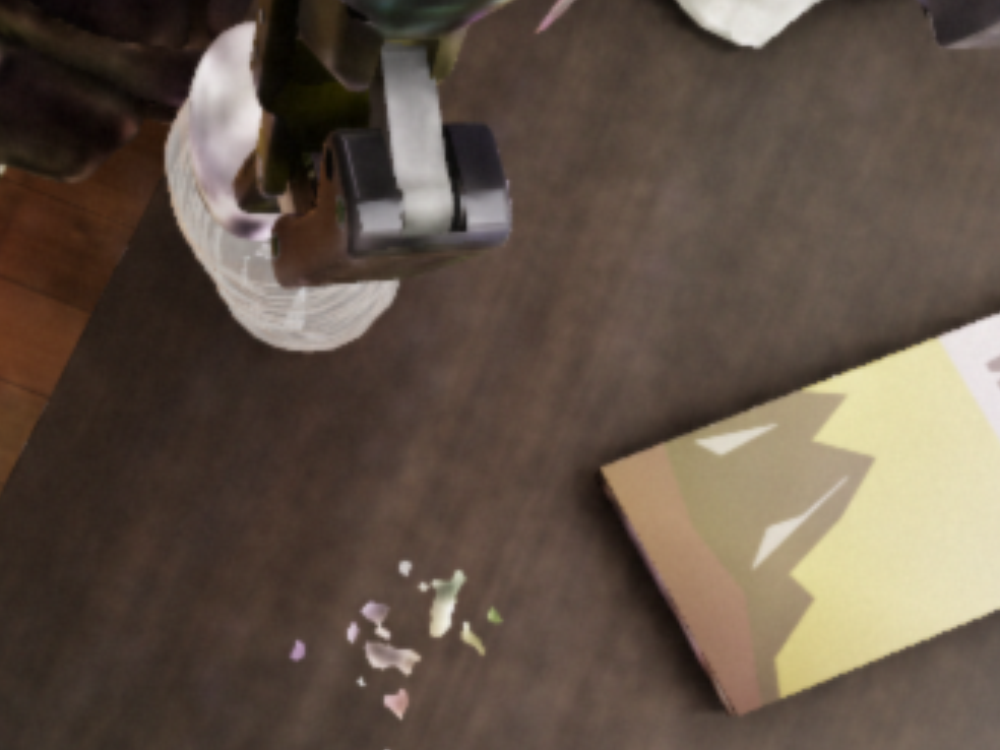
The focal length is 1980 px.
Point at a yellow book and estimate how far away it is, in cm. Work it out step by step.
Position in the image: (833, 507)
Edges: (858, 369), (963, 622)
Apparent size = sqrt((963 - 858)^2 + (622 - 369)^2) = 274 px
Actual size: about 8.7 cm
Depth = focal length * actual size / apparent size = 1980 * 8.7 / 274 = 62.9 cm
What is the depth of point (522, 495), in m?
0.650
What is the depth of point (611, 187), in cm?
67.8
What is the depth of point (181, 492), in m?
0.642
